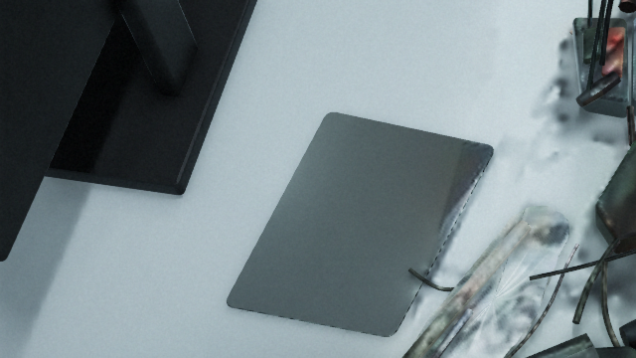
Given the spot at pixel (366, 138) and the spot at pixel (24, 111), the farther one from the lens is the spot at pixel (366, 138).
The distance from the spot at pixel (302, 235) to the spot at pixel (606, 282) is ten inches.
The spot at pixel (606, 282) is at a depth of thirty-five inches.
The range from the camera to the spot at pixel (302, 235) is thirty-nine inches.
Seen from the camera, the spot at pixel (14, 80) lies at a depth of thirty-four inches.
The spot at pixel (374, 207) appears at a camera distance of thirty-nine inches.
